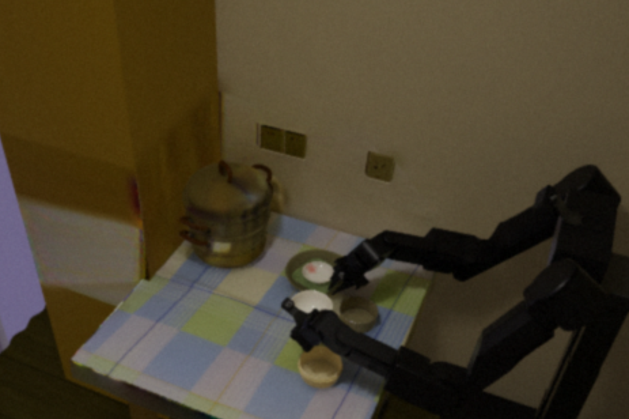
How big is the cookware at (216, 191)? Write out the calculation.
Actual span ≈ 27.7 cm
Edges: (182, 191), (271, 191)
Span in the image = 271 − 182 = 89 px
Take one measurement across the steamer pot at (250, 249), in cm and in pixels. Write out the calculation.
Actual span ≈ 23.8 cm
Edges: (192, 251), (266, 237)
Span in the image = √((266 − 192)² + (251 − 237)²) = 75 px
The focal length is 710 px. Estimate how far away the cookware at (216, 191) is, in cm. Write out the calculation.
Depth = focal length × actual span ÷ span in the image = 710 × 27.7 ÷ 89 = 221.0 cm
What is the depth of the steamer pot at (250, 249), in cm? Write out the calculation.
Depth = focal length × actual span ÷ span in the image = 710 × 23.8 ÷ 75 = 225.3 cm
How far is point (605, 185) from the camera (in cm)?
173.8
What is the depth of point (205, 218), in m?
2.105
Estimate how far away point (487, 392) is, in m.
2.507
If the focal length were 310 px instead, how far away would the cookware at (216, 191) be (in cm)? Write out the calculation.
Depth = focal length × actual span ÷ span in the image = 310 × 27.7 ÷ 89 = 96.5 cm
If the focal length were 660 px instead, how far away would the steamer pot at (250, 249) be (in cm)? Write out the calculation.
Depth = focal length × actual span ÷ span in the image = 660 × 23.8 ÷ 75 = 209.4 cm
